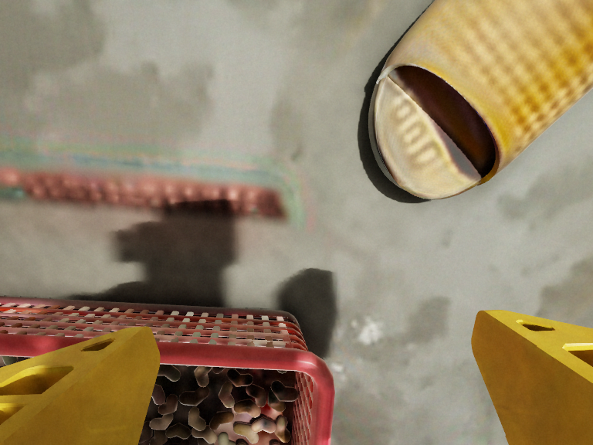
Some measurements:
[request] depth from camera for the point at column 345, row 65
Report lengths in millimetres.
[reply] 201 mm
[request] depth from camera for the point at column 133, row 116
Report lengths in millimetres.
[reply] 209 mm
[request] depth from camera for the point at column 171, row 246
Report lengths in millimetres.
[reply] 230 mm
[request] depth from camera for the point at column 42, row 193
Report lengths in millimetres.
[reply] 222 mm
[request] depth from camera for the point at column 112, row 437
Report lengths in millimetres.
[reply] 75 mm
